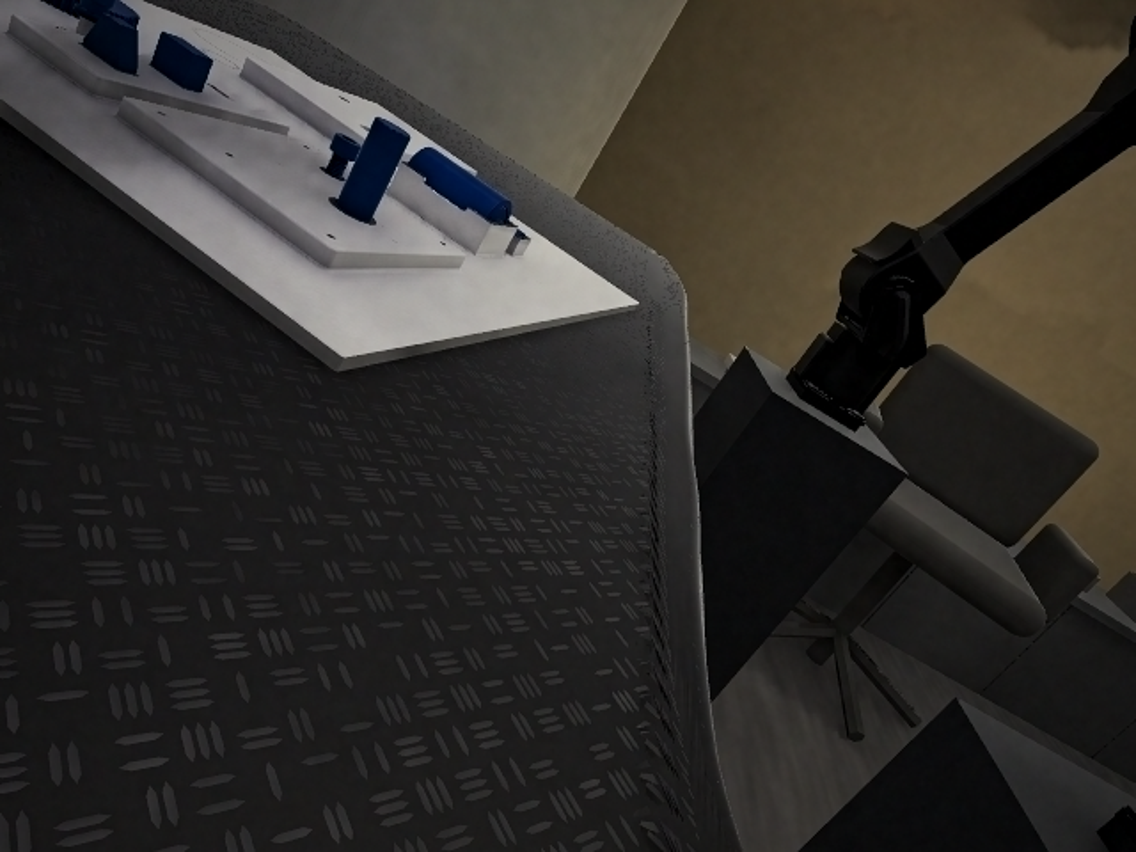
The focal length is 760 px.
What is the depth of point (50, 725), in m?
0.102
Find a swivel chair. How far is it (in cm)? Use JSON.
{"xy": [929, 524], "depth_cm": 170.6}
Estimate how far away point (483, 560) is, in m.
0.191
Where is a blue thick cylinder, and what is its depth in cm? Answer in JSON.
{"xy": [442, 180], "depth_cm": 42.9}
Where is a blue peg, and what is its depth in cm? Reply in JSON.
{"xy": [375, 146], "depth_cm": 31.7}
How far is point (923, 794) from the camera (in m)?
0.278
